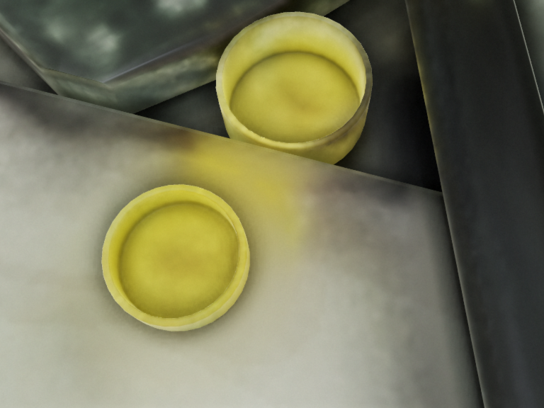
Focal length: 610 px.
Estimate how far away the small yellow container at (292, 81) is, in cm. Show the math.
Real size ≈ 3.5 cm
Edge pixels: (219, 62), (369, 101)
Size in pixels = √((369 − 219)² + (101 − 62)²) = 155 px
Depth = focal length × real size / size in pixels = 610 × 3.5 / 155 = 13.8 cm
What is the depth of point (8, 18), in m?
0.138
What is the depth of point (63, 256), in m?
0.122
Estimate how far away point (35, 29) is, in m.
0.138
